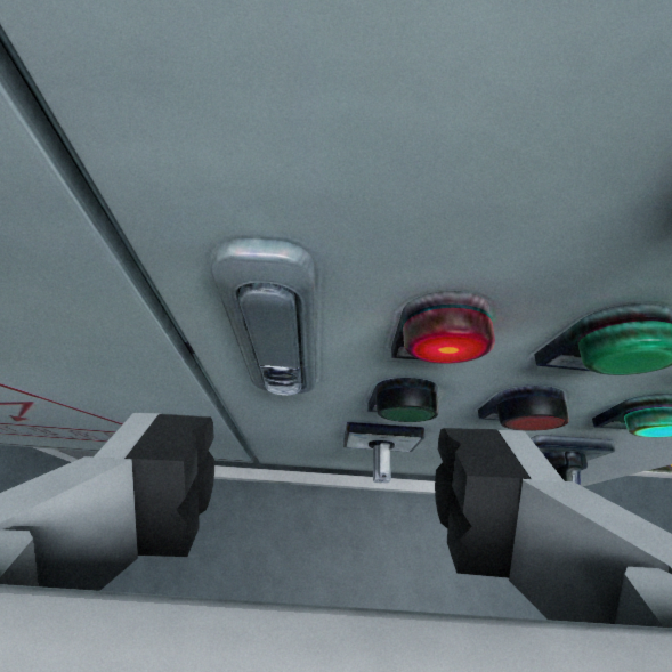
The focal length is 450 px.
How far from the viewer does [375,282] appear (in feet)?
0.457

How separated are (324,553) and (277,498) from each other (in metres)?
0.185

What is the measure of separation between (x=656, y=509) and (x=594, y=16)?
5.292 feet

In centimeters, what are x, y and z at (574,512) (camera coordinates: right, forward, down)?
(3.1, 6.6, 2.3)

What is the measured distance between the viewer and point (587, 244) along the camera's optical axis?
11.8cm

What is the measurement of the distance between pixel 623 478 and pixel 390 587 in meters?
0.727

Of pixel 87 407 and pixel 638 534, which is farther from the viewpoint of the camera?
pixel 87 407

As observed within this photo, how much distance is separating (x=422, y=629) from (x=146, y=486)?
5.0 centimetres

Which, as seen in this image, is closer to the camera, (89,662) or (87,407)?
(89,662)

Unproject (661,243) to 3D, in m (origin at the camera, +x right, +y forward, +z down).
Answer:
(0.082, 0.117, -0.025)

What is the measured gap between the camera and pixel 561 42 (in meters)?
0.069

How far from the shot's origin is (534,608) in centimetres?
124.8

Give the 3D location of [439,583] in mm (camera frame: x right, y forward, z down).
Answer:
(253, 1256, 610)

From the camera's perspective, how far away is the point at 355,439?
312mm

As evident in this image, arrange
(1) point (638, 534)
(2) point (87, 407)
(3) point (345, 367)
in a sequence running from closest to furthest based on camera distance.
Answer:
(1) point (638, 534)
(3) point (345, 367)
(2) point (87, 407)

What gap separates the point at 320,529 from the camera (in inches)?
50.69

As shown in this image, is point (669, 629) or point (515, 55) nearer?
point (669, 629)

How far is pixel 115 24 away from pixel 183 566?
137.9 cm

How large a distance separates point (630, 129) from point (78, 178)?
0.402 feet

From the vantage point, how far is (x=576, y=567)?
67 millimetres

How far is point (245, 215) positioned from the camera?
0.364 ft

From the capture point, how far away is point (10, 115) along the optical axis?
0.275 ft

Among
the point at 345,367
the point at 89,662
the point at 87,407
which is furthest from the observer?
the point at 87,407
